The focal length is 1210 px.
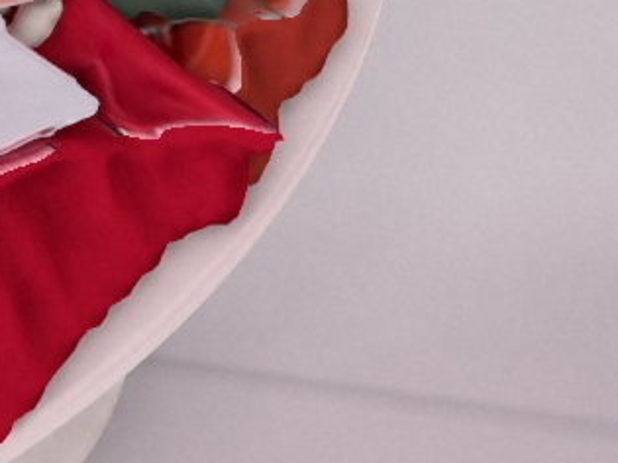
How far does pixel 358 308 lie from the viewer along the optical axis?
1278 mm

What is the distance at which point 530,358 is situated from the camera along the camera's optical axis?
1.272 metres

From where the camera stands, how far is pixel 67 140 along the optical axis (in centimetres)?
47.1

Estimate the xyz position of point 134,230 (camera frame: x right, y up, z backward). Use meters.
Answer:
(-0.075, 0.000, -0.514)

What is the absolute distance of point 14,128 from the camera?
1.524 feet

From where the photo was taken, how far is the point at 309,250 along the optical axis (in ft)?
4.294

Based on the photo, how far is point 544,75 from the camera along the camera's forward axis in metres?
1.478

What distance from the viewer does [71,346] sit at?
0.502m

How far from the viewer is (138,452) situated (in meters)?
1.164

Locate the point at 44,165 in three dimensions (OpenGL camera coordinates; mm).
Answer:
(-102, 25, -458)

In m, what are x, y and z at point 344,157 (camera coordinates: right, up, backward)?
(0.038, 0.084, -1.380)

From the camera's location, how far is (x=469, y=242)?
1.338 metres
